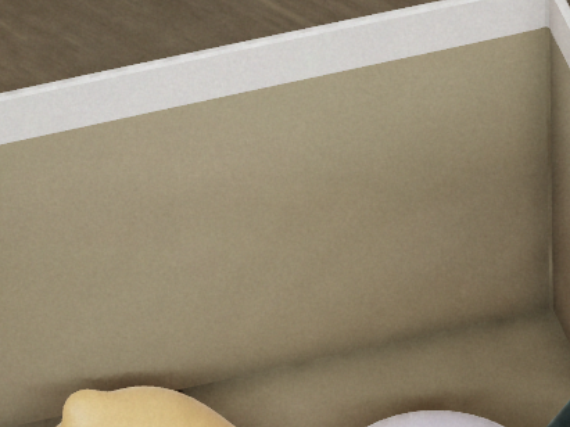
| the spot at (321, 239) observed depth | 38.0 inches |
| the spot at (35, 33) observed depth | 42.7 inches |
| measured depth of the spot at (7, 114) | 36.0 inches |
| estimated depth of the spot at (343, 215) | 37.8 inches |
